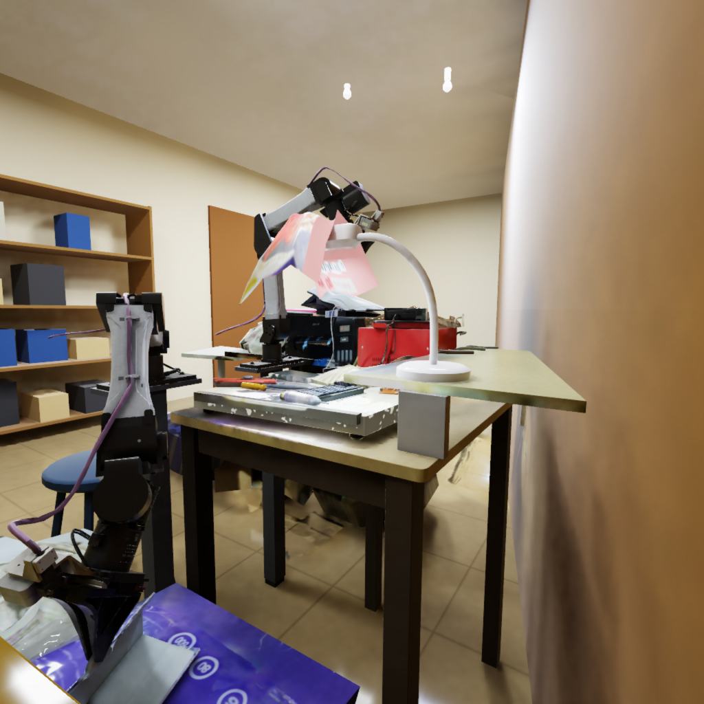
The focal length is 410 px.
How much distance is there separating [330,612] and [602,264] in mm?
1261

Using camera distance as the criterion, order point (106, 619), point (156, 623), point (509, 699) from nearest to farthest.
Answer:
point (106, 619)
point (156, 623)
point (509, 699)

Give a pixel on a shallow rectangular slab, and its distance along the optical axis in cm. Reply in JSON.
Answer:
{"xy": [348, 410], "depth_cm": 64.1}

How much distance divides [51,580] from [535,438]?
1.090m

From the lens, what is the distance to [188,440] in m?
0.781

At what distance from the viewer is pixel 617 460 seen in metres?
0.448

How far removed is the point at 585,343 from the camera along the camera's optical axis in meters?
0.613

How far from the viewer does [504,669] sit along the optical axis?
3.550 feet

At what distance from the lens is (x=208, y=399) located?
0.734 m

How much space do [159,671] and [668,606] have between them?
0.649m

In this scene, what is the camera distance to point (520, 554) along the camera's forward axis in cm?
138.4

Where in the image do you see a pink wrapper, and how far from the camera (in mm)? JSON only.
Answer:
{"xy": [307, 228], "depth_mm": 614}

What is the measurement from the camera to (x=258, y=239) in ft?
4.130

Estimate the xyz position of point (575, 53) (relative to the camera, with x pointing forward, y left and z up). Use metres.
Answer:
(0.781, -0.429, 0.573)

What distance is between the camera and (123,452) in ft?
1.798

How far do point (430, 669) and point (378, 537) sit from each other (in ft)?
1.143

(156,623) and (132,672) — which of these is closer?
(132,672)

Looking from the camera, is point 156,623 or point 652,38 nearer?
point 652,38

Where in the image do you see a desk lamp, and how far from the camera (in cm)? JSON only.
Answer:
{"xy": [337, 239], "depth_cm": 60.2}

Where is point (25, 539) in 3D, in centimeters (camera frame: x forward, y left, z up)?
(41.4, 33.2, -19.0)
